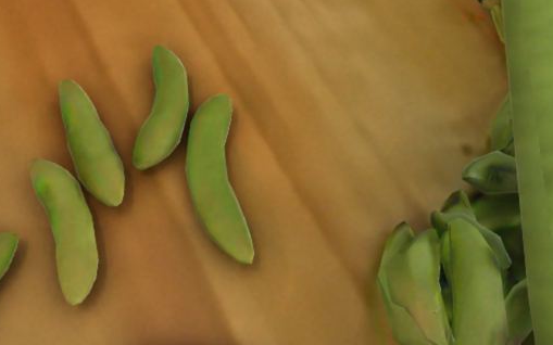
Q1. Depth estimate for the spot at pixel (x=479, y=245), please. Report lengths in cm. Say it as you would aloud.
A1. Twenty centimetres

Q2. Camera-to-spot at pixel (x=537, y=284) range (cm)? Say it as you would aloud.
A2. Thirteen centimetres

Q3. Which is closer: the spot at pixel (x=474, y=305), the spot at pixel (x=536, y=1)?
A3. The spot at pixel (x=536, y=1)

Q4. In terms of distance to the camera, which is greater: the spot at pixel (x=431, y=268) or the spot at pixel (x=514, y=73)?
A4. The spot at pixel (x=431, y=268)

Q5. Tell me the distance from the viewpoint to the spot at pixel (x=400, y=244). Report lengths in cm. Say it as you would aloud.
A5. Twenty-two centimetres

Q6. Work out how far the spot at pixel (x=514, y=73) is from the spot at pixel (x=479, y=245). Report lengths in cm. Say it as you would aloud.
A6. Seven centimetres

